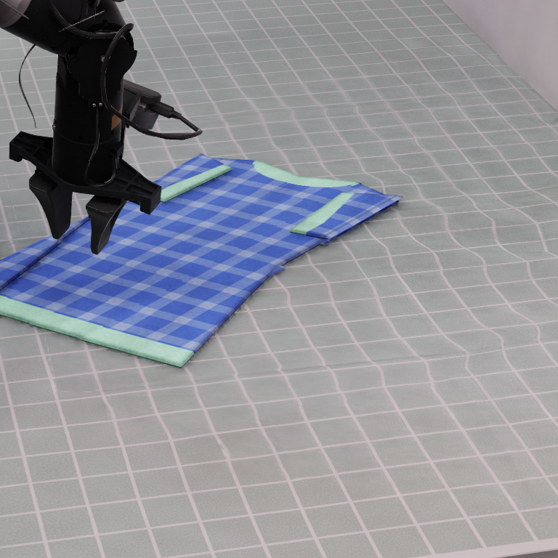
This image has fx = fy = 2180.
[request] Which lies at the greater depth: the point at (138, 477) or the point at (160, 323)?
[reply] The point at (160, 323).
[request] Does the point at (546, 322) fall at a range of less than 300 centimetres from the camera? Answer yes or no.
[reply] Yes.
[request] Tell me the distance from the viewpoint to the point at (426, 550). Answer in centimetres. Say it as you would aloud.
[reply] One hundred sixty-one centimetres.
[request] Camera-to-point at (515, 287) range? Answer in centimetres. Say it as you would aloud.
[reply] Two hundred five centimetres.
